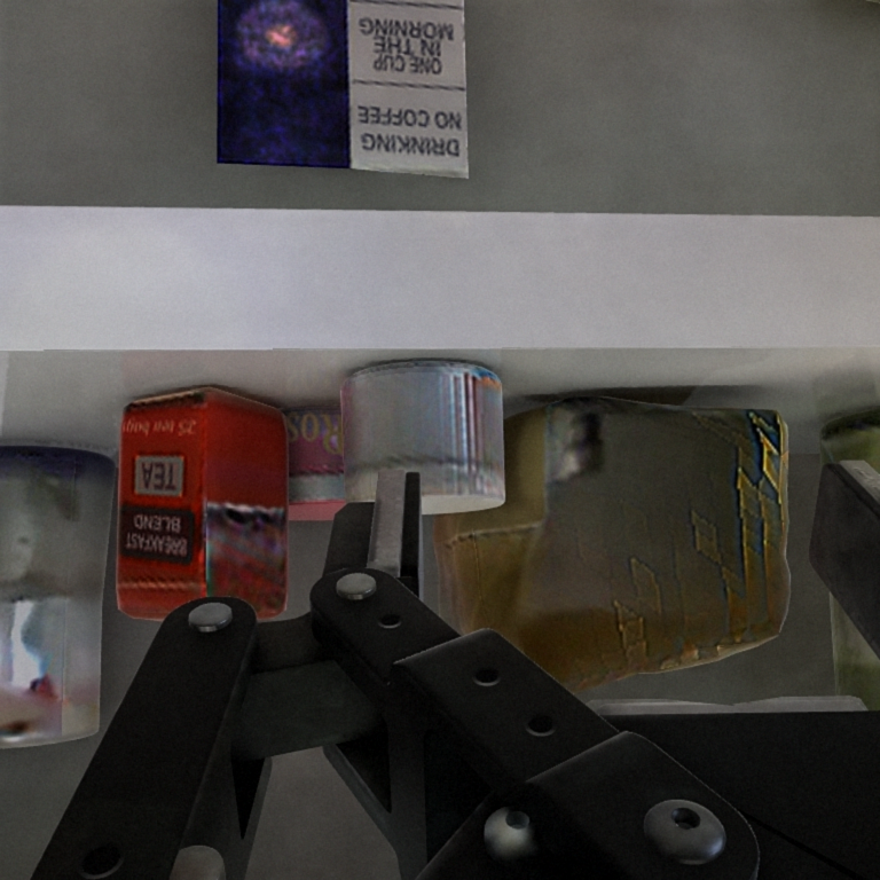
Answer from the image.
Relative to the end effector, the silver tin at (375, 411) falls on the left.
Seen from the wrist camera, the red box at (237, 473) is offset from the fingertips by four inches left.
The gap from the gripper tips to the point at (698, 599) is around five inches.
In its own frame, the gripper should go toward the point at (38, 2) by nine inches left and four inches up.
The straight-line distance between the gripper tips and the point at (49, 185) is fifteen inches.
